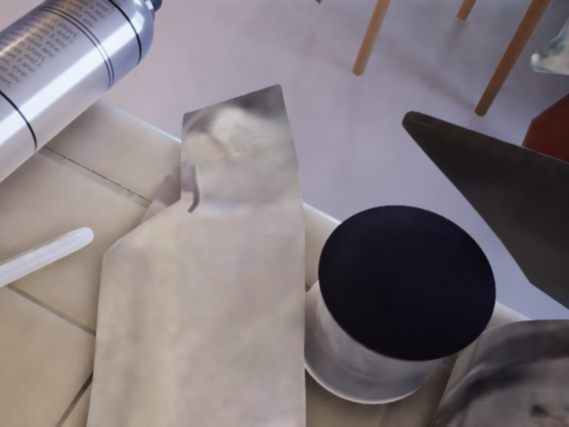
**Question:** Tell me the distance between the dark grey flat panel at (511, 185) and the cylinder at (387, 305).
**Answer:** Approx. 0.059m.

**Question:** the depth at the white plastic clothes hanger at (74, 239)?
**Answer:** Approx. 0.250m.

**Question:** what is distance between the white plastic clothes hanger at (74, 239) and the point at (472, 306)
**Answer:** Approx. 0.149m.

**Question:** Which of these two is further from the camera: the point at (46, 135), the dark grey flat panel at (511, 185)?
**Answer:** The point at (46, 135).

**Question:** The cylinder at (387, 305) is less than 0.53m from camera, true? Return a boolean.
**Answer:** True

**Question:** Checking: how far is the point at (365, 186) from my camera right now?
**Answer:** Approx. 1.502m.

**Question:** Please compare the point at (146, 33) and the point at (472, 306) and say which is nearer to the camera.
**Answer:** The point at (472, 306).

